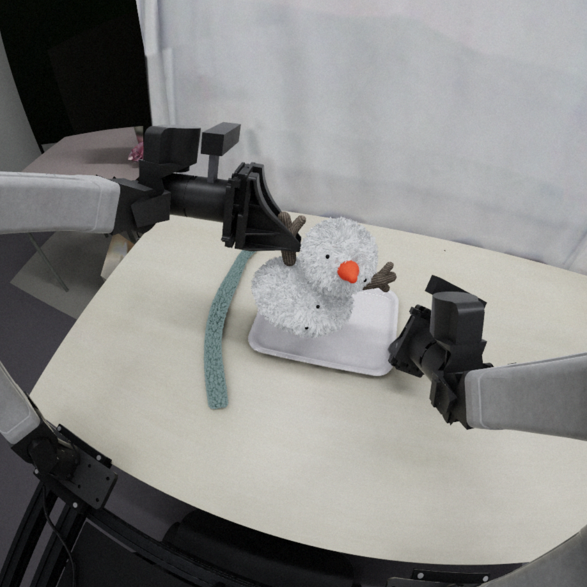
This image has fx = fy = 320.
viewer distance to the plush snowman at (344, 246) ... 38 centimetres
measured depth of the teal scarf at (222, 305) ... 62 centimetres
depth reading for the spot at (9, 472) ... 95 centimetres
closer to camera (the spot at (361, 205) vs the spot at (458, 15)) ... the spot at (458, 15)
